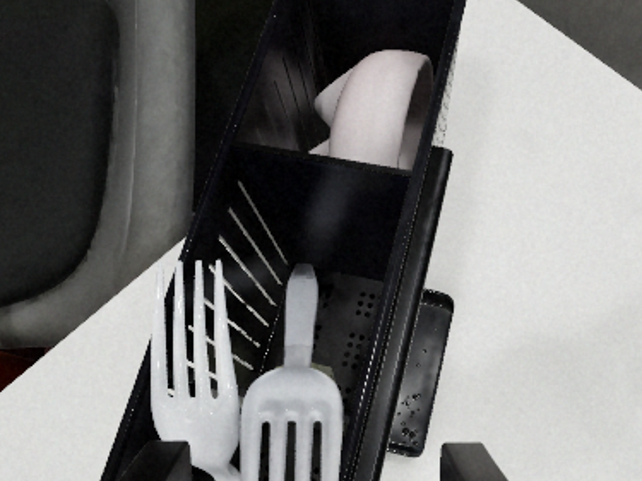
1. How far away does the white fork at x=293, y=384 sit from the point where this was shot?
13.4 centimeters
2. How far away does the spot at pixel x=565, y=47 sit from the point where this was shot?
30.3 centimeters
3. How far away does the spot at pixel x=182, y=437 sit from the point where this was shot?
13.7 centimeters
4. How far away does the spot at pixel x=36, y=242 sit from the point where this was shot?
54.9 centimeters
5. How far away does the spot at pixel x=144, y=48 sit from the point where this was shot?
51.5 centimeters
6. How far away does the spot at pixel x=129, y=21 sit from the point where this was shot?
68.1 centimeters
